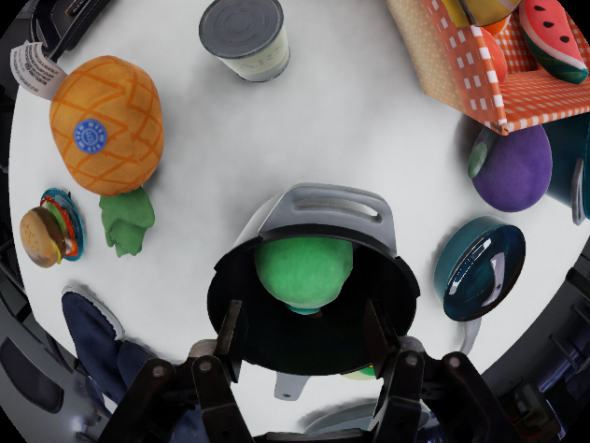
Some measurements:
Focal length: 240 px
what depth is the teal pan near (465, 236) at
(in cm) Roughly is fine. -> The camera is separated from the teal pan near (465, 236) by 17 centimetres.
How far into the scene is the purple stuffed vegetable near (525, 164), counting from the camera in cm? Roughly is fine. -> The purple stuffed vegetable near (525, 164) sits 11 centimetres from the camera.
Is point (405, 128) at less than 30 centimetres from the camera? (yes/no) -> yes
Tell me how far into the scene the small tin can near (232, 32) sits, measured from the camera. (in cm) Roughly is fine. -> The distance from the camera to the small tin can near (232, 32) is 9 centimetres.
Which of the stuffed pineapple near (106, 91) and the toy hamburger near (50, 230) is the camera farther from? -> Between the stuffed pineapple near (106, 91) and the toy hamburger near (50, 230), the more distant from the lens is the toy hamburger.
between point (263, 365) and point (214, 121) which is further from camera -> As for point (263, 365) and point (214, 121), the farther away is point (214, 121).
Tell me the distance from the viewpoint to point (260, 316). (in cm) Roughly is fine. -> Seen from the camera, point (260, 316) lies at a depth of 17 centimetres.
